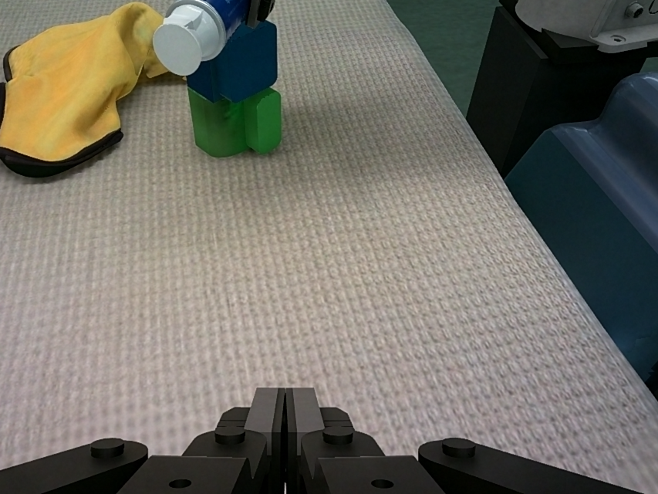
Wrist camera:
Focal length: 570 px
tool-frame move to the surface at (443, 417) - 3.9 in right, 2.4 in down, 9.2 in forward
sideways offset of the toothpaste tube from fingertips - 2.2 in left
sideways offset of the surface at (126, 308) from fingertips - 4.7 in left
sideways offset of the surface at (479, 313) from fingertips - 5.5 in right
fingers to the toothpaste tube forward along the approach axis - 7.3 in
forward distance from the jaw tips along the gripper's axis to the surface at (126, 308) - 11.6 in
